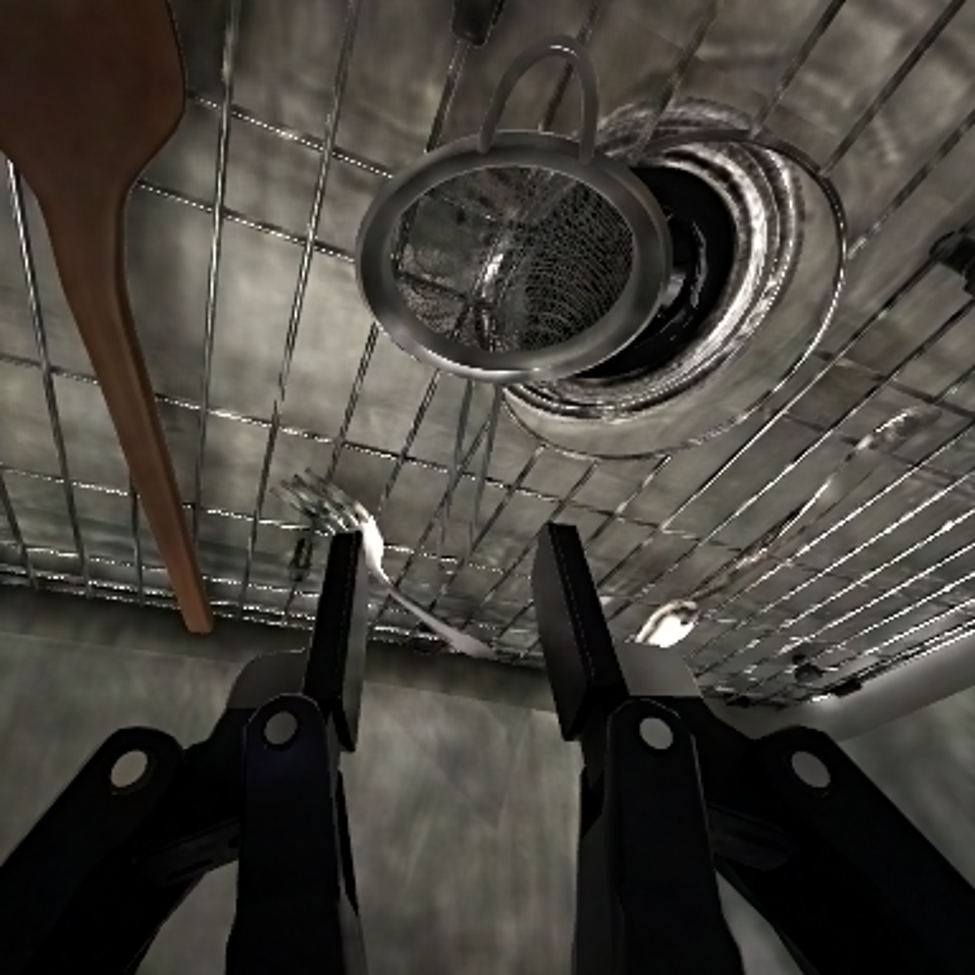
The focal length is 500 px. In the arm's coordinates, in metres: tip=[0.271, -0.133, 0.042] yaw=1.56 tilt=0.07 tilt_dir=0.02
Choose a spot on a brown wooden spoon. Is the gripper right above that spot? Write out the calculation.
Brown wooden spoon: at (72, 140)
Spot straight below the gripper: (442, 310)
Gap right in the image ≈ -0.098 m
Gap up in the image ≈ 0.064 m
Image right, in the arm's axes = (cos(yaw), sin(yaw)) = (cos(1.56), sin(1.56)) = (0.011, 1.000)
Image up, in the arm's axes = (-sin(yaw), cos(yaw)) = (-1.000, 0.011)
Move = gap right × image right + gap up × image up = -0.098 × (0.011, 1.000) + 0.064 × (-1.000, 0.011) = (-0.065, -0.097) m
Target = tip + move = (0.271, -0.133) + (-0.065, -0.097) = (0.206, -0.230) m
Length of the move = √((-0.065)² + (-0.097)²) = 0.117 m
Lined up (within 0.02 m)? 0.117 ≥ 0.02, so no
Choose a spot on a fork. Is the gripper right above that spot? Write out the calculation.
Fork: at (435, 623)
Spot straight below the gripper: (442, 310)
Gap right in the image ≈ -0.001 m
Gap up in the image ≈ -0.169 m
Image right, in the arm's axes = (cos(yaw), sin(yaw)) = (cos(1.56), sin(1.56)) = (0.011, 1.000)
Image up, in the arm's axes = (-sin(yaw), cos(yaw)) = (-1.000, 0.011)
Move = gap right × image right + gap up × image up = -0.001 × (0.011, 1.000) + (-0.169) × (-1.000, 0.011) = (0.169, -0.003) m
Target = tip + move = (0.271, -0.133) + (0.169, -0.003) = (0.440, -0.136) m
Length of the move = √(0.169² + (-0.003)²) = 0.169 m
Lined up (within 0.02 m)? 0.169 ≥ 0.02, so no
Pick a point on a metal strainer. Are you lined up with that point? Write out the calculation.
Metal strainer: at (633, 204)
Spot straight below the gripper: (442, 310)
Gap right in the image ≈ 0.036 m
Gap up in the image ≈ 0.060 m
Image right, in the arm's axes = (cos(yaw), sin(yaw)) = (cos(1.56), sin(1.56)) = (0.011, 1.000)
Image up, in the arm's axes = (-sin(yaw), cos(yaw)) = (-1.000, 0.011)
Move = gap right × image right + gap up × image up = 0.036 × (0.011, 1.000) + 0.060 × (-1.000, 0.011) = (-0.060, 0.037) m
Target = tip + move = (0.271, -0.133) + (-0.060, 0.037) = (0.211, -0.096) m
Length of the move = √((-0.060)² + 0.037²) = 0.070 m
Lined up (within 0.02 m)? 0.070 ≥ 0.02, so no
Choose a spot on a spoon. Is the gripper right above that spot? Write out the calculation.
Spoon: at (676, 625)
Spot straight below the gripper: (442, 310)
Gap right in the image ≈ 0.145 m
Gap up in the image ≈ -0.181 m
Image right, in the arm's axes = (cos(yaw), sin(yaw)) = (cos(1.56), sin(1.56)) = (0.011, 1.000)
Image up, in the arm's axes = (-sin(yaw), cos(yaw)) = (-1.000, 0.011)
Move = gap right × image right + gap up × image up = 0.145 × (0.011, 1.000) + (-0.181) × (-1.000, 0.011) = (0.183, 0.143) m
Target = tip + move = (0.271, -0.133) + (0.183, 0.143) = (0.454, 0.010) m
Length of the move = √(0.183² + 0.143²) = 0.232 m
Lined up (within 0.02 m)? 0.232 ≥ 0.02, so no
